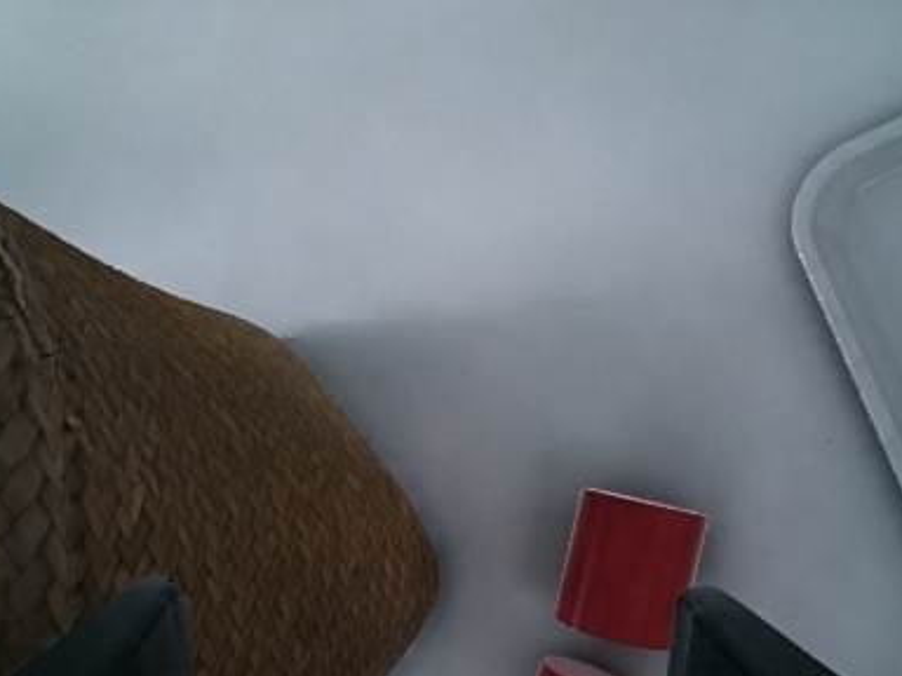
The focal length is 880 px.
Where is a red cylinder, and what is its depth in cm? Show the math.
Location: (640, 559)
Endpoints: (613, 642), (645, 500)
Size in pixels = sqrt((645 - 613)**2 + (642 - 500)**2) = 146 px
Physical size ~ 5.0 cm
Depth = focal length * physical size / size in pixels = 880 * 5.0 / 146 = 30.1 cm
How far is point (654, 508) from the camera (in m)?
0.30
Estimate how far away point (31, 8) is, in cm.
49.0
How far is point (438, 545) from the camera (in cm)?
37.6
